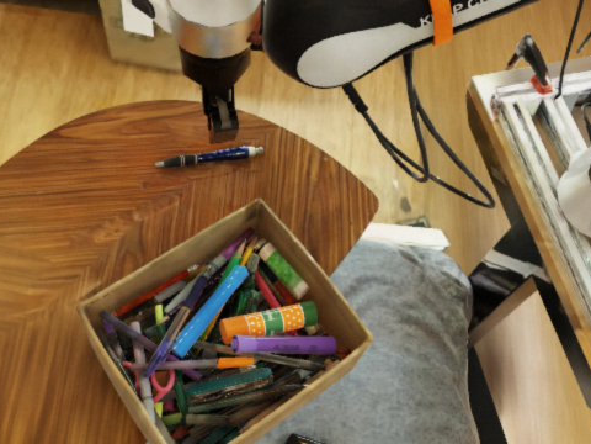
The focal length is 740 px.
So how far away from us is the red pencil at (152, 294) in this picture?
(1) 31.7 inches (2) 16.1 inches
(1)
What's the depth of the purple broad marker at (302, 345) in this frame?
(1) 19.4 inches (2) 30.8 inches
(2)
Which is closer to the camera if you compare the orange glue stick at (256, 322) and the spot at pixel (122, 213)?
(1) the spot at pixel (122, 213) (2) the orange glue stick at (256, 322)
(2)
If I drew a straight line from the red pencil at (152, 294) to the spot at pixel (192, 275), how long would it be?
(1) 17.7 inches (2) 2.0 inches (3) 8.6 inches (4) 4.1 inches
(2)
